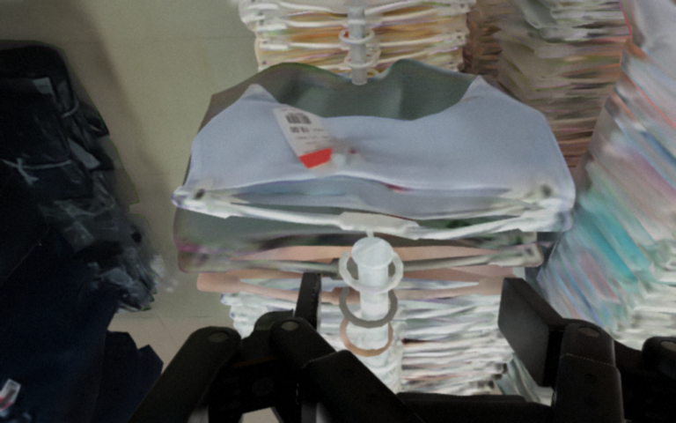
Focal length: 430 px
how far away is the lavender garment near (393, 170) from the white clothes rack near (372, 254)
Roughly is fine. Don't use digits. Answer: Four inches.
Of the two, the white clothes rack near (372, 254) and the lavender garment near (393, 170), which one is farther back? Answer: The lavender garment.
At what distance from the camera does the surface at (653, 161) appear? Roughly is fine. Don't use digits. Answer: Fourteen inches.
The surface at (529, 74) — depth? Roughly is fine. Don't use digits. Answer: Twenty-four inches.
What's the z-distance of the surface at (113, 174) from the camera? Roughly is fine. Don't use digits. Answer: Seventy-two inches.
Depth of the surface at (317, 363) from the viewer? Roughly is fine. Don't use digits. Answer: Four inches.
The surface at (291, 22) — depth? Roughly is fine. Don't use digits. Answer: Twenty-one inches.
